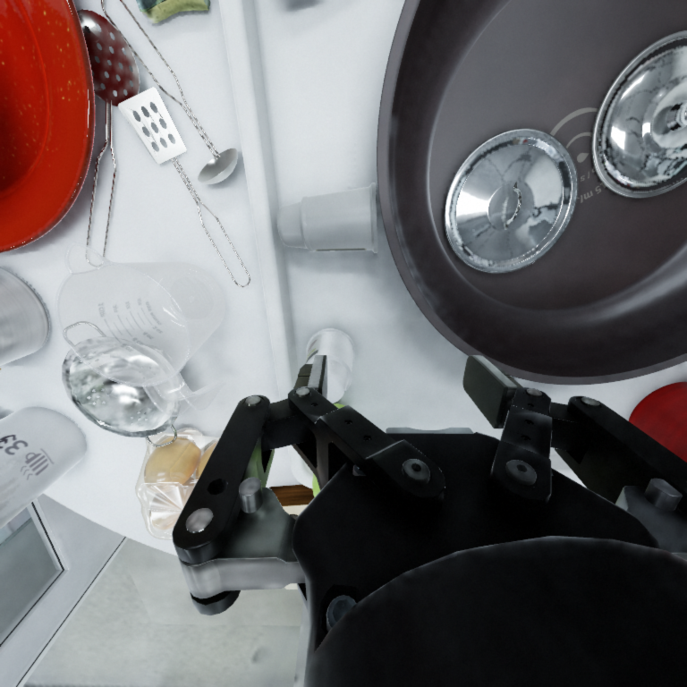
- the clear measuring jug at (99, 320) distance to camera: 20.6 centimeters
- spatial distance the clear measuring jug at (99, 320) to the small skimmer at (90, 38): 18.4 centimeters
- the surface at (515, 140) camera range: 20.2 centimeters
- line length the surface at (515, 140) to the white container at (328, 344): 19.9 centimeters
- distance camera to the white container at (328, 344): 23.4 centimeters
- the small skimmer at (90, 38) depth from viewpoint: 18.7 centimeters
